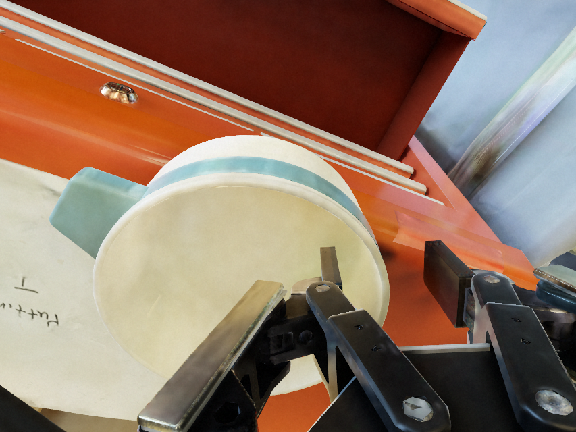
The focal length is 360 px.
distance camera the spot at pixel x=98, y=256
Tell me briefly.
Approximately 13.8 cm.
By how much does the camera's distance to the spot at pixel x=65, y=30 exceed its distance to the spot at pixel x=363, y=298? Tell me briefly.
14.3 cm more distance.
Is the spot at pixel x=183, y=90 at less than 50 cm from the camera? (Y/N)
Y.
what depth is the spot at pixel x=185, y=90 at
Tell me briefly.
30.9 cm or so.
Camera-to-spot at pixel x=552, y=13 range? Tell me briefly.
54.3 cm, roughly.
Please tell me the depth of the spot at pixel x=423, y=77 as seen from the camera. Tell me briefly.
43.4 cm.
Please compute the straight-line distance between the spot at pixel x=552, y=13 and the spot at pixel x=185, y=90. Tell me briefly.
Best guess: 58.6 cm.
